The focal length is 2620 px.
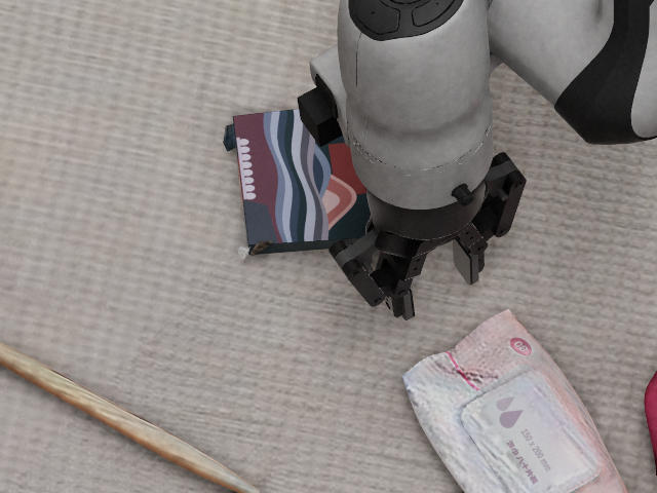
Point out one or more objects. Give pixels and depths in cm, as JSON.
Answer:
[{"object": "tapered wooden stick", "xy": [120, 419], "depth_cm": 174.5}]

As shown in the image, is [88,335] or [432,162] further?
[88,335]

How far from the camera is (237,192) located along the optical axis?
71.73 inches

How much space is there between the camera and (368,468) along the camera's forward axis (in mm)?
1759

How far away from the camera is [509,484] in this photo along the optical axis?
1735 mm

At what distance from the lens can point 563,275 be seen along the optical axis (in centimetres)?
181.3

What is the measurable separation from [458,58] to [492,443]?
0.358 meters

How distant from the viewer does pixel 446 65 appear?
1476 mm

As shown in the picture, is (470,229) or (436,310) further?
(436,310)

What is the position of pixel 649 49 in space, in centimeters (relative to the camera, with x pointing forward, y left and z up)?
(146.5, -17.9, 11.0)

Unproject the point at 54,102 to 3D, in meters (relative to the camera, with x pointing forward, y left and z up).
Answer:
(1.838, 0.192, 0.101)

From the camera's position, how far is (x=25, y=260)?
1797mm

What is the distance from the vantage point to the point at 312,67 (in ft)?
5.346

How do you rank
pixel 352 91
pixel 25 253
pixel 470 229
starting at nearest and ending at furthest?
pixel 352 91 < pixel 470 229 < pixel 25 253

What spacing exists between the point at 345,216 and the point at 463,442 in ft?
0.589

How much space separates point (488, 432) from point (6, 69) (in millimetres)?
427

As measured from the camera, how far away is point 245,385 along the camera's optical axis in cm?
177.5

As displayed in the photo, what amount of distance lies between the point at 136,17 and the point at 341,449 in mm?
347
